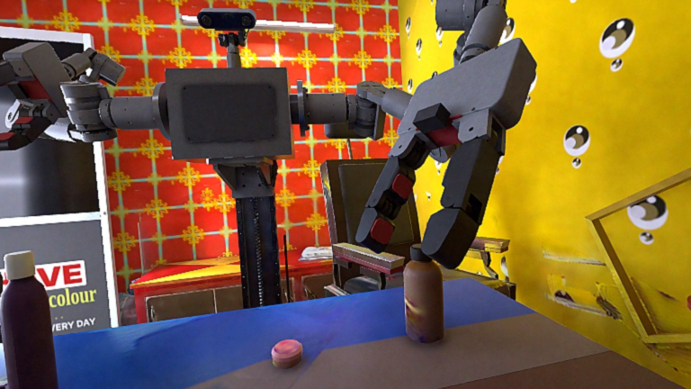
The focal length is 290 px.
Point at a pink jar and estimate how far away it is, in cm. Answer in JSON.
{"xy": [292, 352], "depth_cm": 33.5}
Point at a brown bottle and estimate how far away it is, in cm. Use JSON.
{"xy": [422, 310], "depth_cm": 36.3}
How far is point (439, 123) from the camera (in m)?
0.381
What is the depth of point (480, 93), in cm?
36.3
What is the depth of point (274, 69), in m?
0.803
